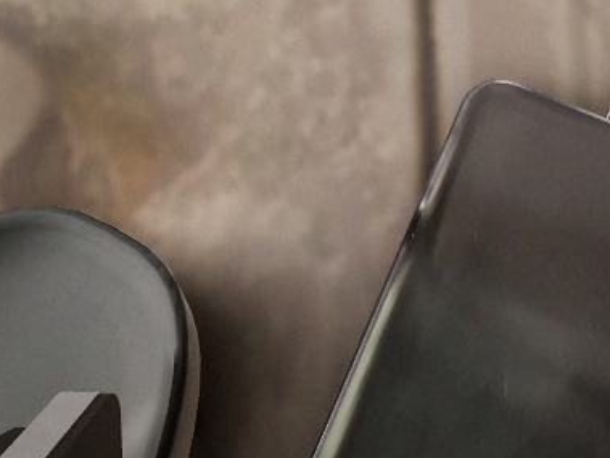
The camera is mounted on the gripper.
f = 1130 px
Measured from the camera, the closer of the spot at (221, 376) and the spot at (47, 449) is the spot at (47, 449).
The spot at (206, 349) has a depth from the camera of 9.2 inches.
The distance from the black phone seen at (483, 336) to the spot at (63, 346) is 3.1 inches.
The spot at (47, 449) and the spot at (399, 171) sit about 5.1 inches from each other.
